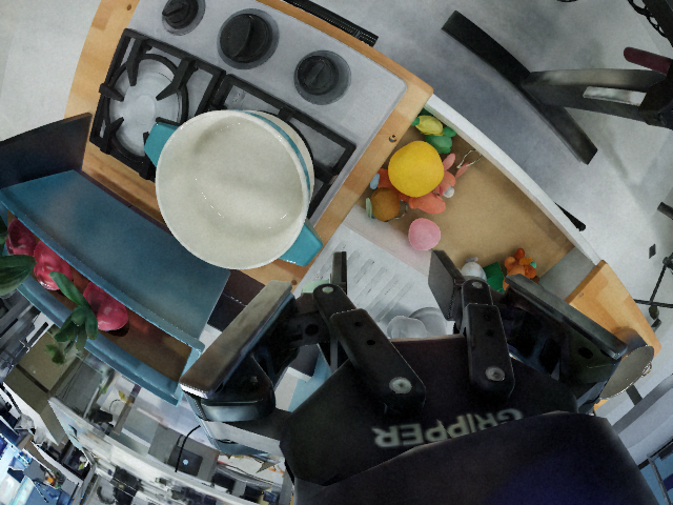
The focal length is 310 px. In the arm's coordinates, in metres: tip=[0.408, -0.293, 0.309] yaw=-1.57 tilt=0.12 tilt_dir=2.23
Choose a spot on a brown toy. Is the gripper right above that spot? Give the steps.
Brown toy: at (385, 199)
Where the gripper would land: (374, 166)
Gap right in the image ≈ 0.013 m
Gap up in the image ≈ -0.032 m
Image right, in the arm's axes = (cos(yaw), sin(yaw)) = (cos(-1.57), sin(-1.57)) = (0.001, -1.000)
Image up, in the arm's axes = (-sin(yaw), cos(yaw)) = (1.000, 0.001)
Move = gap right × image right + gap up × image up = 0.013 × (0.001, -1.000) + (-0.032) × (1.000, 0.001) = (-0.032, -0.013) m
New position = tip + move = (0.408, -0.293) + (-0.032, -0.013) = (0.376, -0.306) m
Distance to move = √((-0.032)² + (-0.013)²) = 0.035 m
Lined up (within 0.02 m)? 0.035 ≥ 0.02, so no
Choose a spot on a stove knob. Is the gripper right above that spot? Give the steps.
Stove knob: at (325, 71)
Where the gripper would land: (374, 166)
Gap right in the image ≈ -0.044 m
Gap up in the image ≈ 0.109 m
Image right, in the arm's axes = (cos(yaw), sin(yaw)) = (cos(-1.57), sin(-1.57)) = (0.001, -1.000)
Image up, in the arm's axes = (-sin(yaw), cos(yaw)) = (1.000, 0.001)
Move = gap right × image right + gap up × image up = -0.044 × (0.001, -1.000) + 0.109 × (1.000, 0.001) = (0.109, 0.044) m
New position = tip + move = (0.408, -0.293) + (0.109, 0.044) = (0.517, -0.249) m
Distance to move = √(0.109² + 0.044²) = 0.118 m
Lined up (within 0.02 m)? 0.118 ≥ 0.02, so no
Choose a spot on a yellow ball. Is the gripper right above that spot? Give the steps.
Yellow ball: at (414, 172)
Where the gripper would land: (374, 166)
Gap right in the image ≈ 0.041 m
Gap up in the image ≈ 0.009 m
Image right, in the arm's axes = (cos(yaw), sin(yaw)) = (cos(-1.57), sin(-1.57)) = (0.001, -1.000)
Image up, in the arm's axes = (-sin(yaw), cos(yaw)) = (1.000, 0.001)
Move = gap right × image right + gap up × image up = 0.041 × (0.001, -1.000) + 0.009 × (1.000, 0.001) = (0.009, -0.041) m
New position = tip + move = (0.408, -0.293) + (0.009, -0.041) = (0.417, -0.334) m
Distance to move = √(0.009² + (-0.041)²) = 0.042 m
Lined up (within 0.02 m)? 0.042 ≥ 0.02, so no
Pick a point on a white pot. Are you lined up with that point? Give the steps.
White pot: at (263, 172)
Where the gripper would land: (374, 166)
Gap right in the image ≈ -0.100 m
Gap up in the image ≈ 0.025 m
Image right, in the arm's axes = (cos(yaw), sin(yaw)) = (cos(-1.57), sin(-1.57)) = (0.001, -1.000)
Image up, in the arm's axes = (-sin(yaw), cos(yaw)) = (1.000, 0.001)
Move = gap right × image right + gap up × image up = -0.100 × (0.001, -1.000) + 0.025 × (1.000, 0.001) = (0.025, 0.100) m
New position = tip + move = (0.408, -0.293) + (0.025, 0.100) = (0.433, -0.193) m
Distance to move = √(0.025² + 0.100²) = 0.103 m
Lined up (within 0.02 m)? 0.103 ≥ 0.02, so no
